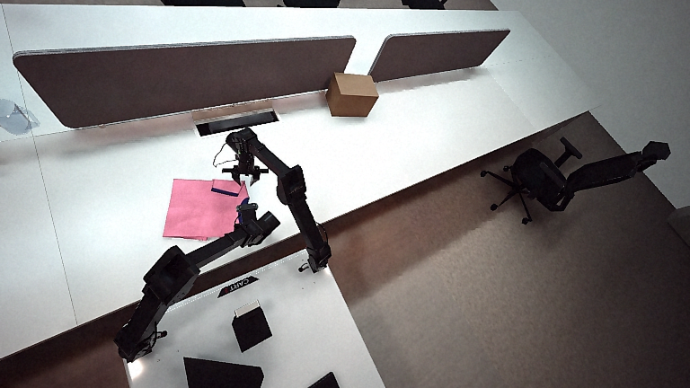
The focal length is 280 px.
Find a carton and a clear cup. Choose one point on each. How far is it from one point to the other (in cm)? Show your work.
Carton: at (350, 89), depth ≈ 141.8 cm
Clear cup: at (12, 125), depth ≈ 93.2 cm
Offset across the image ≈ 118.4 cm
Depth offset = 141.8 − 93.2 = 48.6 cm
Total distance = √(offset across the image² + depth offset²) = √(118.4² + 48.6²) = 128.0 cm
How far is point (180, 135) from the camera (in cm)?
118.1
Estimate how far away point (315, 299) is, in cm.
107.0
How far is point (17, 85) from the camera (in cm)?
105.0
